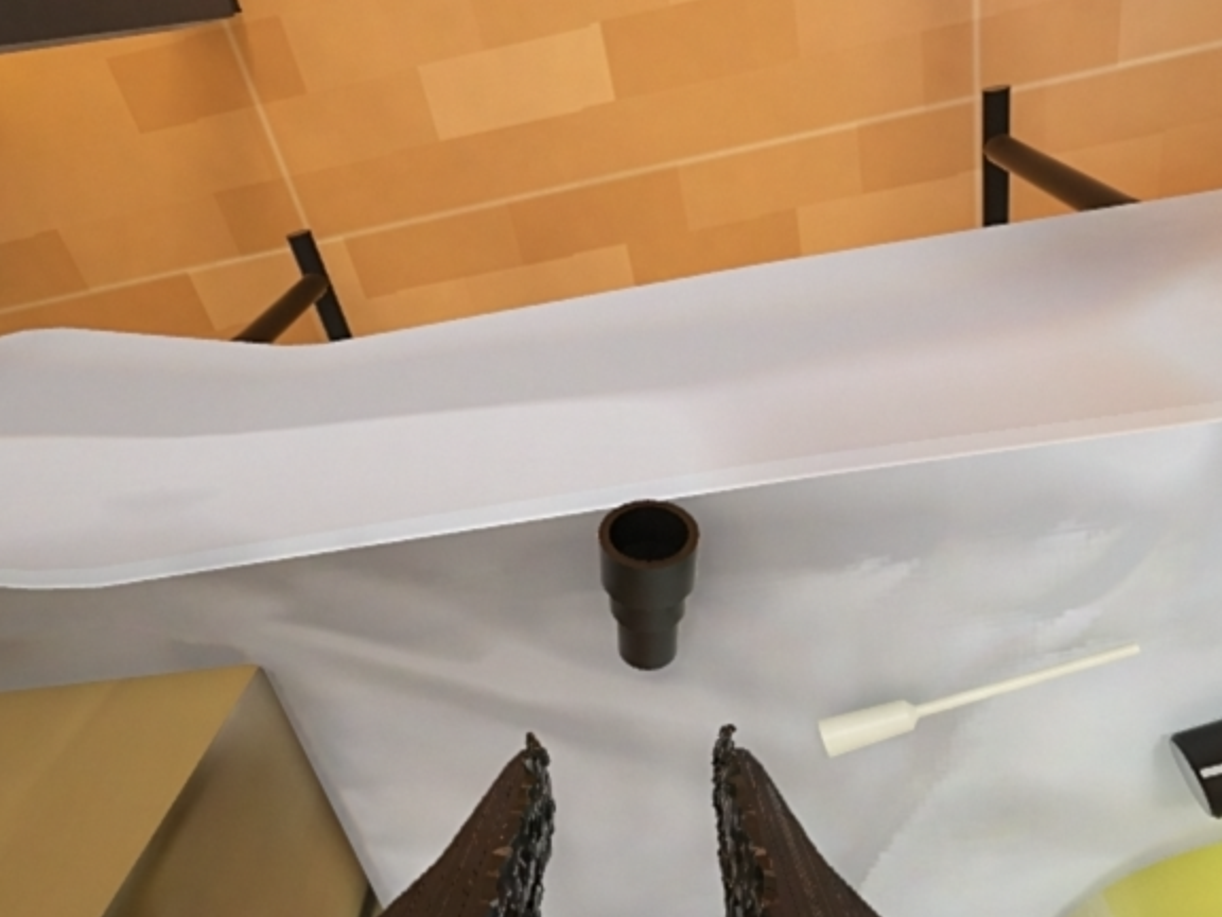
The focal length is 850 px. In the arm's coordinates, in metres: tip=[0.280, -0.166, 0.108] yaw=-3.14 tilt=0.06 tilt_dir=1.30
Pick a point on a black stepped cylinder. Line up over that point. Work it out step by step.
Black stepped cylinder: pixel (662, 578)
Spot straight below the gripper: (638, 647)
Offset right in the image ≈ 0.004 m
Offset up in the image ≈ 0.021 m
Image right, in the arm's axes = (cos(yaw), sin(yaw)) = (cos(-3.14), sin(-3.14)) = (-1.000, -0.002)
Image up, in the arm's axes = (-sin(yaw), cos(yaw)) = (0.002, -1.000)
Move = offset right × image right + offset up × image up = 0.004 × (-1.000, -0.002) + 0.021 × (0.002, -1.000) = (-0.004, -0.021) m
Target = tip + move = (0.280, -0.166) + (-0.004, -0.021) = (0.276, -0.187) m
Length of the move = √((-0.004)² + (-0.021)²) = 0.021 m
Lined up to begin with (within 0.02 m)? 0.021 ≥ 0.02, so no
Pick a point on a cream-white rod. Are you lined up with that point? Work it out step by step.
Cream-white rod: pixel (864, 720)
Spot straight below the gripper: (638, 647)
Offset right in the image ≈ 0.048 m
Offset up in the image ≈ -0.027 m
Image right, in the arm's axes = (cos(yaw), sin(yaw)) = (cos(-3.14), sin(-3.14)) = (-1.000, -0.002)
Image up, in the arm's axes = (-sin(yaw), cos(yaw)) = (0.002, -1.000)
Move = offset right × image right + offset up × image up = 0.048 × (-1.000, -0.002) + (-0.027) × (0.002, -1.000) = (-0.048, 0.027) m
Target = tip + move = (0.280, -0.166) + (-0.048, 0.027) = (0.232, -0.139) m
Length of the move = √((-0.048)² + 0.027²) = 0.055 m
Lined up (within 0.02 m)? 0.055 ≥ 0.02, so no
